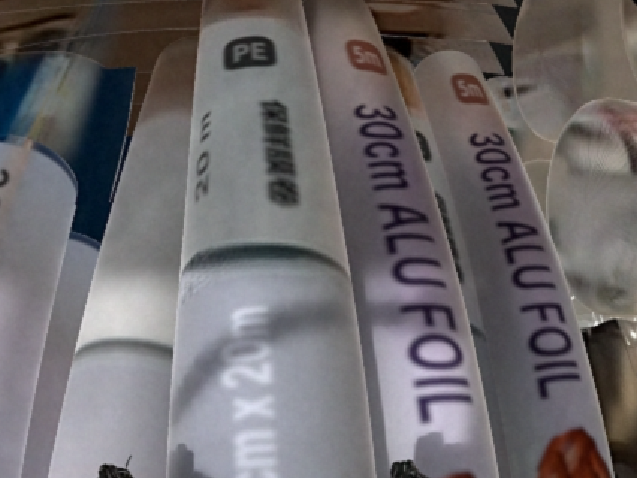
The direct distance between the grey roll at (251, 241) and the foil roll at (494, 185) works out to 112 mm.
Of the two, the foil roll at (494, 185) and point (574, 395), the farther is the foil roll at (494, 185).
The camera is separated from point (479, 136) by 222 mm.
